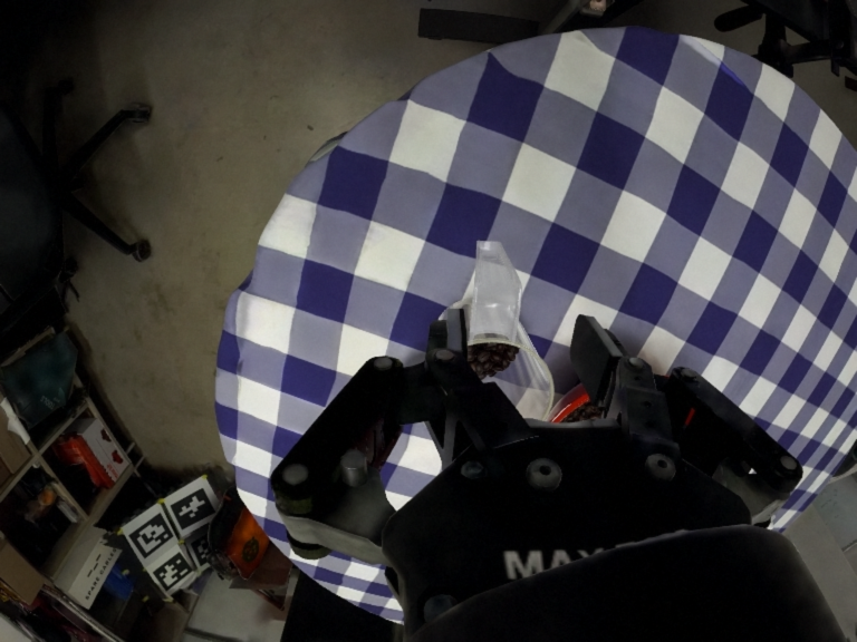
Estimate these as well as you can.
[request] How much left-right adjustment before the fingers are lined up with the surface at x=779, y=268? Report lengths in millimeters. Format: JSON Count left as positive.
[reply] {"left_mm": -275}
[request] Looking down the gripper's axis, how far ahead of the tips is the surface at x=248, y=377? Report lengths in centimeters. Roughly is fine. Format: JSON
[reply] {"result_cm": 13}
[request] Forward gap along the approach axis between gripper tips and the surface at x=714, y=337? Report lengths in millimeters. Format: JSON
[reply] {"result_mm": 124}
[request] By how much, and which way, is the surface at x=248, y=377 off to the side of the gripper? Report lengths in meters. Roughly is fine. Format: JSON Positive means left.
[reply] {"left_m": 0.21}
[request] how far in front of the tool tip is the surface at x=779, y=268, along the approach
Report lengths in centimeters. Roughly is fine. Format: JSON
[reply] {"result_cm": 12}
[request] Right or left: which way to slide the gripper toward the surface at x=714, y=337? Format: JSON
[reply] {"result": "right"}
